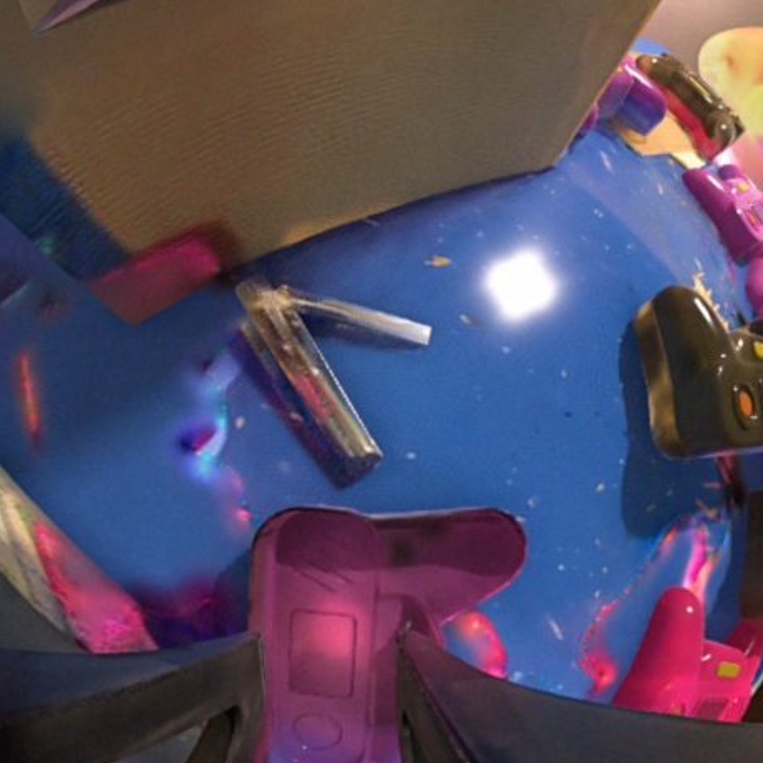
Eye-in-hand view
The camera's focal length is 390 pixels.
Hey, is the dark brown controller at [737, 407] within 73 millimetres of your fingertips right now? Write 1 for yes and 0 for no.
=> 0
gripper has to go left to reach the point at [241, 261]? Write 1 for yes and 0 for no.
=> 1
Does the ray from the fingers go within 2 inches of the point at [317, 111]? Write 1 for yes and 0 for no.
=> 0
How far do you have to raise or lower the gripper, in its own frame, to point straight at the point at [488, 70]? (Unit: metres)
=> The up/down move of the end effector in its own frame that lines it up with the point at [488, 70] is 0.163 metres up.
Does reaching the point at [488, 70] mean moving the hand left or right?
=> Relative to the gripper, the point at [488, 70] is on the right.
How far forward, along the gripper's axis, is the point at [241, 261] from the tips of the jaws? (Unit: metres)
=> The approach-axis offset between the TCP and the point at [241, 261] is 0.062 metres.
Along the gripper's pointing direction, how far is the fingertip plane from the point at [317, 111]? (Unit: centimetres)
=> The approach-axis offset between the TCP and the point at [317, 111] is 1.1 centimetres.
